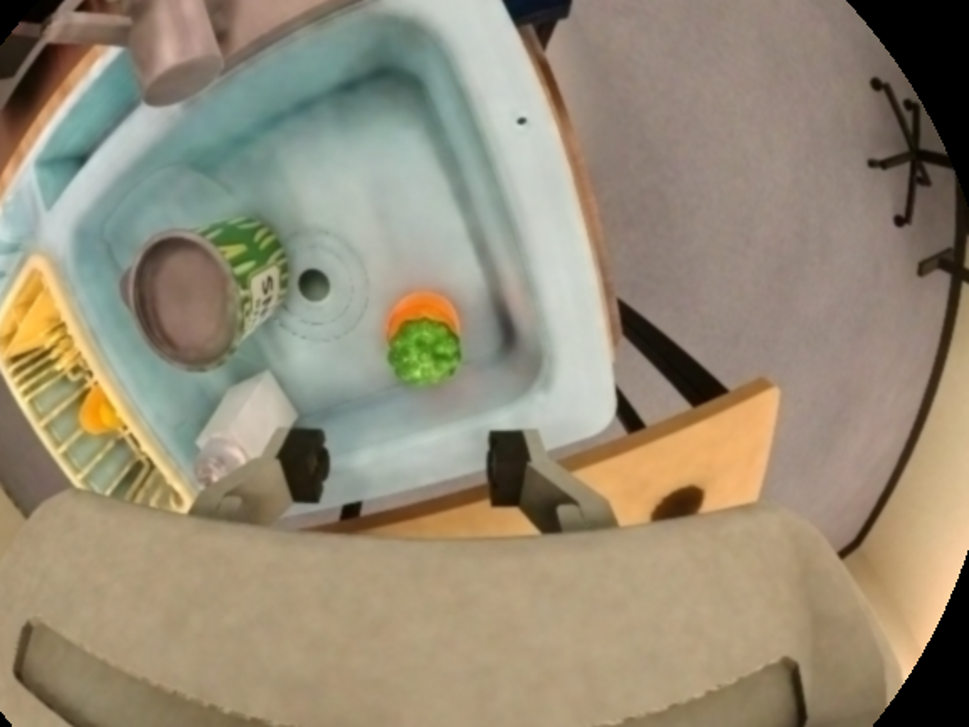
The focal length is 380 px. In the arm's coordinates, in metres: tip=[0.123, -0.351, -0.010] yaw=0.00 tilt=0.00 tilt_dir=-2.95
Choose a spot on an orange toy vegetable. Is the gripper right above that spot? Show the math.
Orange toy vegetable: pixel (418, 352)
Going straight down, the gripper lands at: (415, 370)
Error right in the picture: about 0.002 m
Error up in the picture: about 0.008 m
Picture right, in the arm's axes = (cos(yaw), sin(yaw)) = (cos(0.00), sin(0.00)) = (1.000, 0.000)
Picture up, in the arm's axes = (-sin(yaw), cos(yaw)) = (0.000, 1.000)
Move = error right * picture right + error up * picture up = 0.002 * (1.000, 0.000) + 0.008 * (0.000, 1.000) = (0.002, 0.008) m
New position = tip + move = (0.123, -0.351) + (0.002, 0.008) = (0.125, -0.343) m
Length of the move = sqrt(0.002^2 + 0.008^2) = 0.008 m
Lined up (within 0.02 m)? 0.008 < 0.02, so yes
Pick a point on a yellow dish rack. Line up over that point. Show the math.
Yellow dish rack: pixel (12, 330)
Going straight down, the gripper lands at: (415, 370)
Error right in the picture: about -0.304 m
Error up in the picture: about 0.033 m
Picture right, in the arm's axes = (cos(yaw), sin(yaw)) = (cos(0.00), sin(0.00)) = (1.000, 0.000)
Picture up, in the arm's axes = (-sin(yaw), cos(yaw)) = (0.000, 1.000)
Move = error right * picture right + error up * picture up = -0.304 * (1.000, 0.000) + 0.033 * (0.000, 1.000) = (-0.304, 0.033) m
New position = tip + move = (0.123, -0.351) + (-0.304, 0.033) = (-0.181, -0.318) m
Length of the move = sqrt((-0.304)^2 + 0.033^2) = 0.306 m
Lined up before the move (within 0.02 m)? 0.306 >= 0.02, so no
